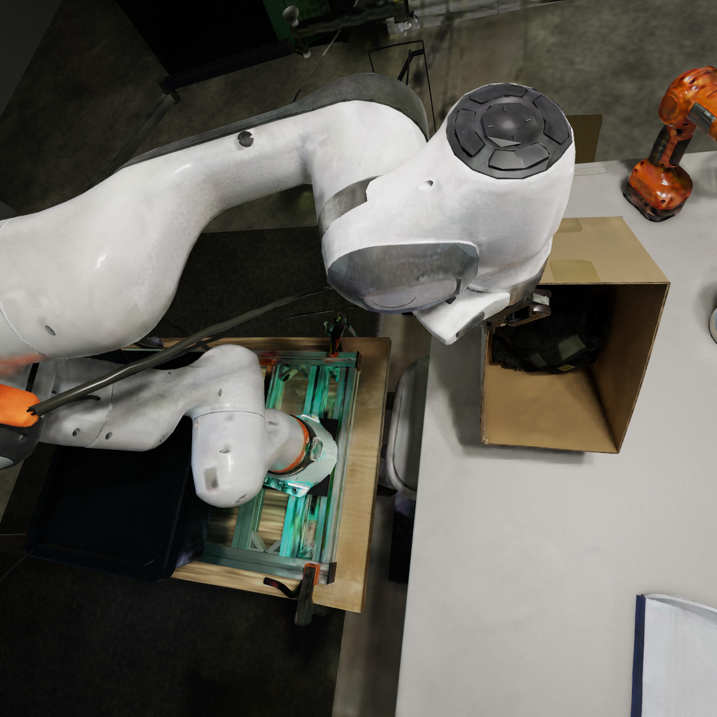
lens-to-surface at (400, 403) distance (centimeters): 115
z offset the orange cordless drill at (657, 199) from the surface at (465, 327) (centimeters): 43
the surface at (387, 177) z-depth (centimeters): 28
